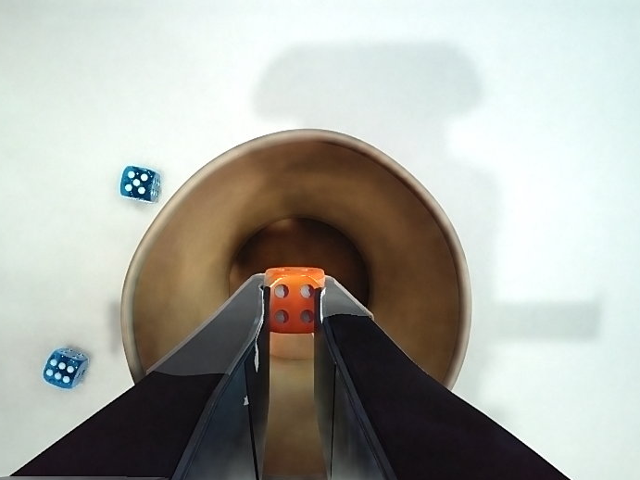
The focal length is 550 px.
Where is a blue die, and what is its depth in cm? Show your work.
Position in the image: (70, 365)
Edges: (47, 360), (84, 375)
Span in the image = sqrt((84 - 47)^2 + (375 - 360)^2) = 40 px
Physical span ≈ 1.5 cm
Distance from the camera = focal length * physical span / span in the image = 550 * 1.5 / 40 = 20.6 cm
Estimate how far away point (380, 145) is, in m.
0.211
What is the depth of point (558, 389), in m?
0.212
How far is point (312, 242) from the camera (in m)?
0.207
